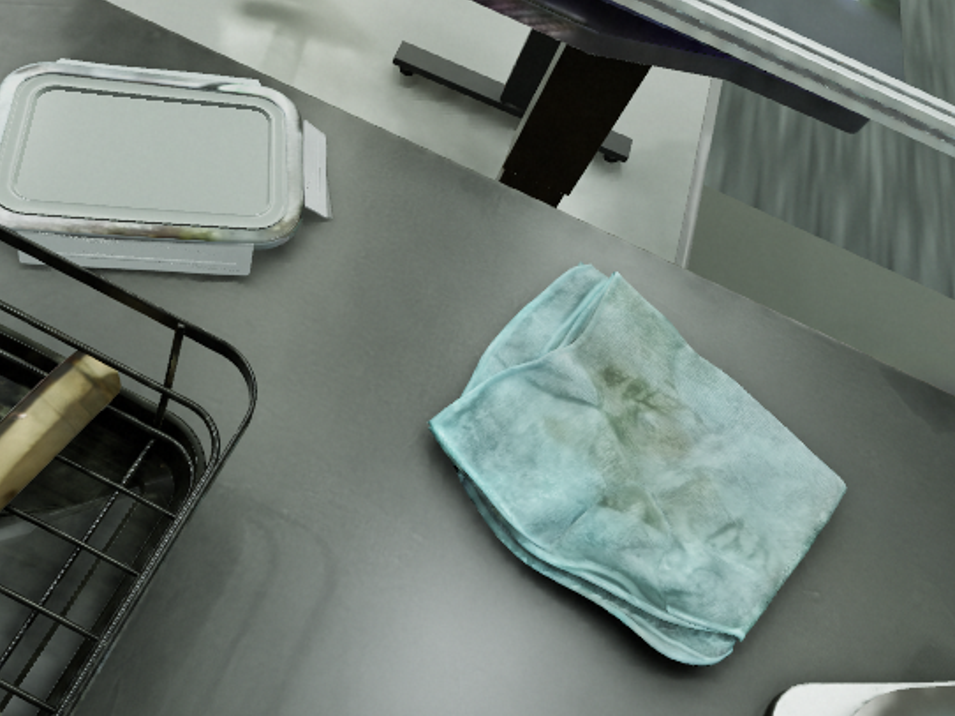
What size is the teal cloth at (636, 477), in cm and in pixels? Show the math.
Physical size ≈ 20.0 cm
Edges: (491, 344), (770, 601)
Size in pixels = √((770 - 491)² + (601 - 344)²) = 379 px
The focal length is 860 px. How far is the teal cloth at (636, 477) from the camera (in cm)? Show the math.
Distance from the camera = focal length × physical size / size in pixels = 860 × 20.0 / 379 = 45.4 cm
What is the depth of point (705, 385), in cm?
52.2
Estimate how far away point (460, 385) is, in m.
0.49
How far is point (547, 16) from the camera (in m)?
0.69
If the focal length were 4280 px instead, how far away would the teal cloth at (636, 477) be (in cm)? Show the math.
Distance from the camera = focal length × physical size / size in pixels = 4280 × 20.0 / 379 = 225.9 cm
